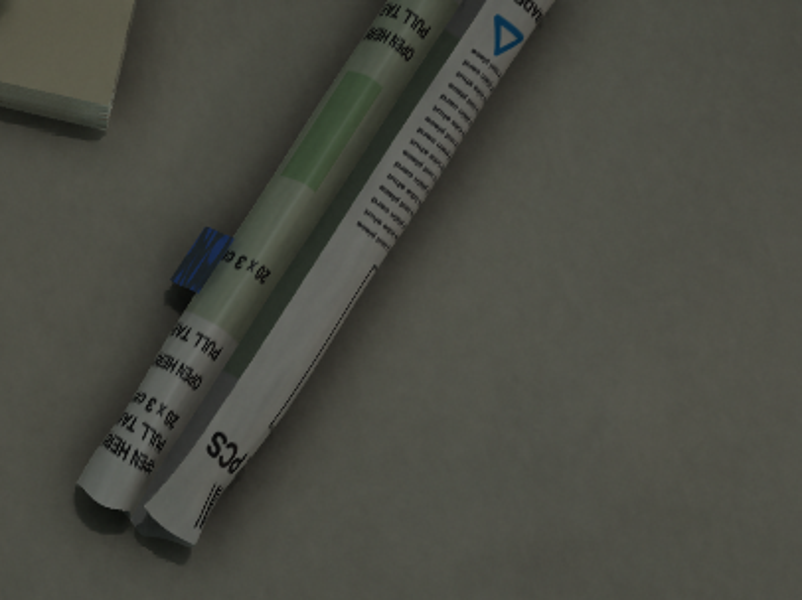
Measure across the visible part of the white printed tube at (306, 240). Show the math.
True size ≈ 2.5 cm
Edge pixels: (252, 206), (369, 281)
Size in pixels = sqrt((369 - 252)^2 + (281 - 206)^2) = 139 px
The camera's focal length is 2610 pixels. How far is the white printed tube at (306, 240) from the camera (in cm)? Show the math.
Depth = focal length * true size / size in pixels = 2610 * 2.5 / 139 = 46.9 cm
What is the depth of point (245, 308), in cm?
46.4
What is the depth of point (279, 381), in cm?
46.1
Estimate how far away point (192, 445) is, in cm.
46.9
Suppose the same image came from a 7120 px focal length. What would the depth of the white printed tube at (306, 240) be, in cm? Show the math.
Depth = focal length * true size / size in pixels = 7120 * 2.5 / 139 = 128.1 cm
